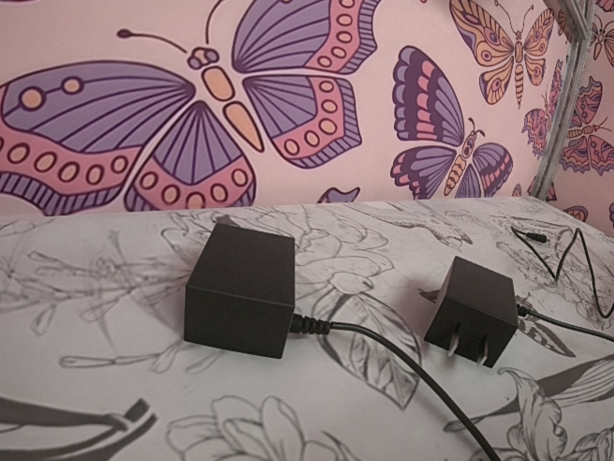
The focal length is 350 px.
What depth does the camera see the spot at pixel (294, 235) at, in millimetres? Just the number. 207
Which is at a greater distance from the camera, the spot at pixel (425, 263) or the spot at pixel (339, 275)? spot at pixel (425, 263)
distance from camera to the spot at pixel (0, 365), in millimetres? Just the number. 71
whats closer to the camera the spot at pixel (145, 284) or the spot at pixel (191, 344) spot at pixel (191, 344)
depth from camera for the spot at pixel (226, 422)
[millimetres] Just the number. 86
Judging from the image, how far is the spot at pixel (145, 284) from the spot at pixel (294, 235), in millimetres? Just the number. 97
